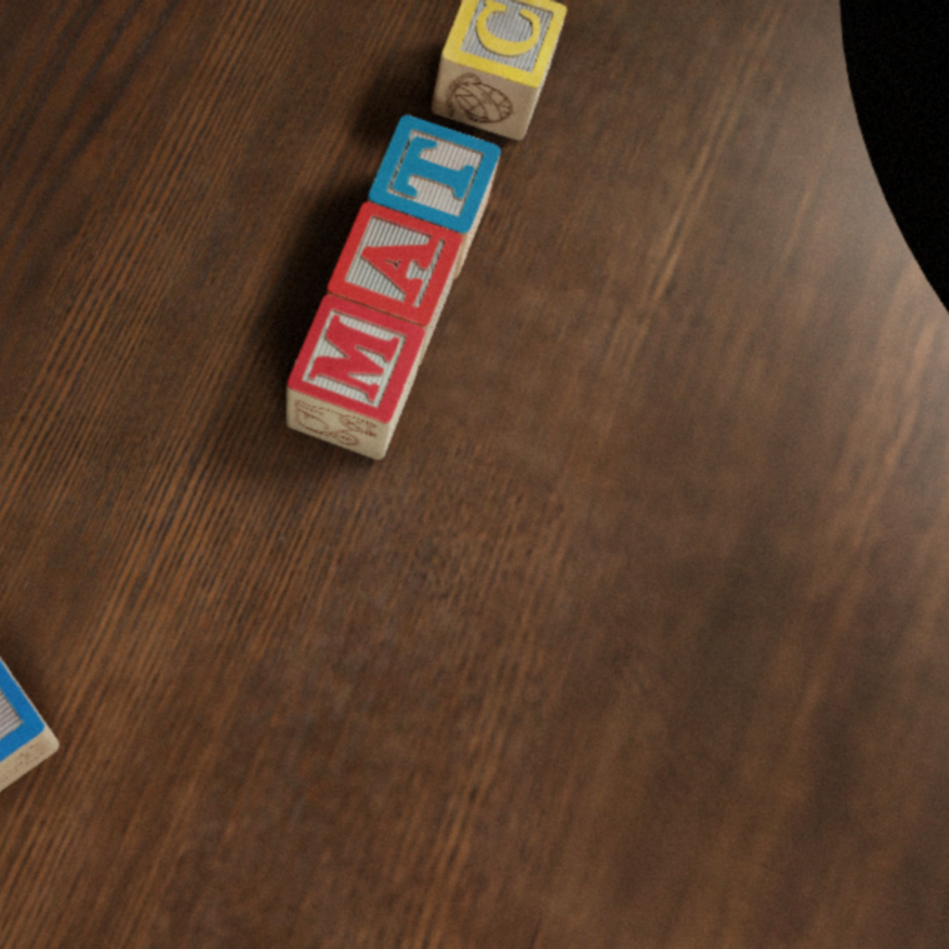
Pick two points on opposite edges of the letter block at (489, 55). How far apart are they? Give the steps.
Physical size: about 3.0 cm
Edges: (446, 42), (547, 74)
Size in the image = sqrt((547 - 446)^2 + (74 - 42)^2) = 106 px
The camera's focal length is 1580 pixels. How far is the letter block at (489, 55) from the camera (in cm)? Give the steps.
Distance from the camera = focal length * physical size / size in the image = 1580 * 3.0 / 106 = 44.7 cm
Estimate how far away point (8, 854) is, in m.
0.414
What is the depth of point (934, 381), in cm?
45.4
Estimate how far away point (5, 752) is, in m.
0.392
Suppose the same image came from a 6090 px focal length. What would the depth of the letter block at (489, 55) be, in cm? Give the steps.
Distance from the camera = focal length * physical size / size in the image = 6090 * 3.0 / 106 = 172.4 cm
